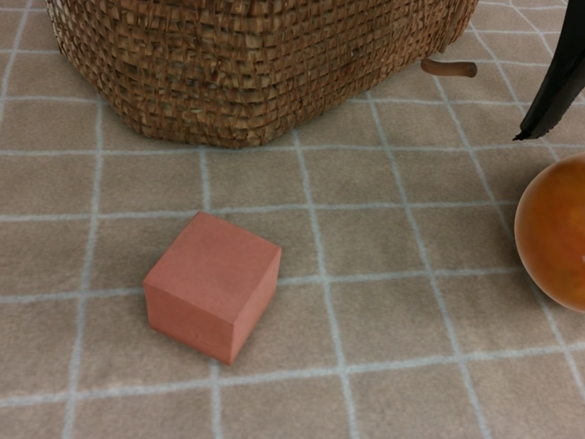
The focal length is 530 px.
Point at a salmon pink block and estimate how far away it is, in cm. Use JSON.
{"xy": [191, 276], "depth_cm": 17.5}
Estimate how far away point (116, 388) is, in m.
0.18
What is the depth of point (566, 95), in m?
0.23
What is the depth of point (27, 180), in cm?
23.2
